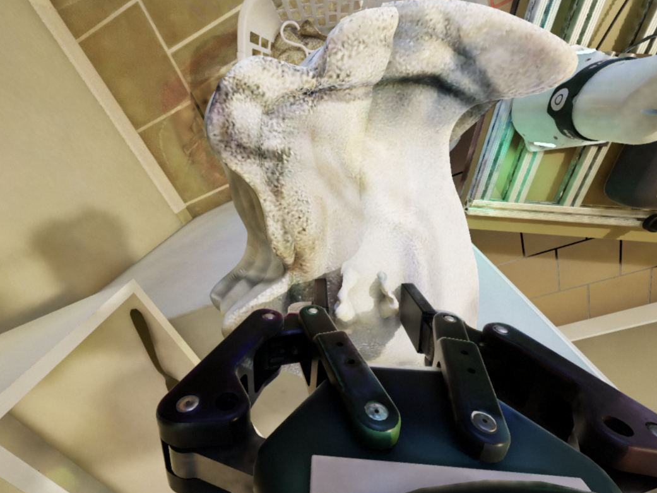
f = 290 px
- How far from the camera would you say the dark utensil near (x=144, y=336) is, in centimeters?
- 35.9 centimetres
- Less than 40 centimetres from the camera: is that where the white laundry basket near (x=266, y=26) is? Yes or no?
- No
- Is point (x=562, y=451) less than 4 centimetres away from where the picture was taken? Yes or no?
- No
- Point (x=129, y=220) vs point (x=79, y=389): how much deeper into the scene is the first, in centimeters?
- 44.4 centimetres
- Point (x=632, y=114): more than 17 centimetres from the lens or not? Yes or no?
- Yes
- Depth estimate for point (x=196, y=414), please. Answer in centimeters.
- 7.0 centimetres
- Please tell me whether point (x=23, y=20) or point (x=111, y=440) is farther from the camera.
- Point (x=23, y=20)
